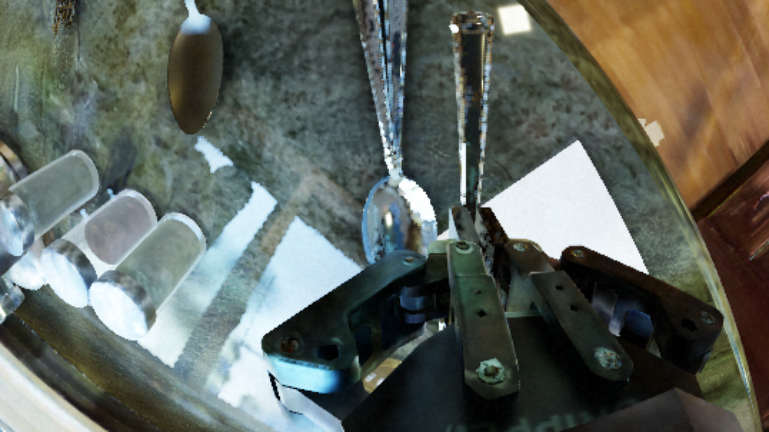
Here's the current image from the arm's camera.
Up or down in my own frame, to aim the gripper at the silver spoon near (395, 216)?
down

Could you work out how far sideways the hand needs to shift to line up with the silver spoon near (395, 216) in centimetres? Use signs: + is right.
-3.2

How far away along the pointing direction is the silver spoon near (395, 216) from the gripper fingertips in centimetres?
6.1

